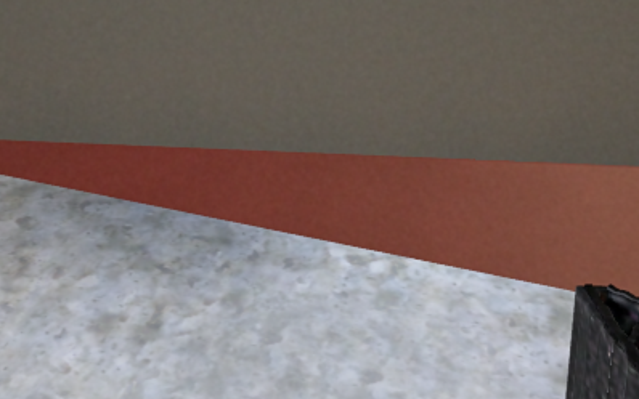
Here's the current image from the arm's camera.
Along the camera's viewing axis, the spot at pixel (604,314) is ten centimetres out.
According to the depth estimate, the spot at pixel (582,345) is ten centimetres from the camera.
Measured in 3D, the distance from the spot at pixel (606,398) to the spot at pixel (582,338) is one centimetre.
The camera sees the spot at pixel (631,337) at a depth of nine centimetres.
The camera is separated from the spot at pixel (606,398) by ten centimetres.
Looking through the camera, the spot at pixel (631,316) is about ten centimetres away.
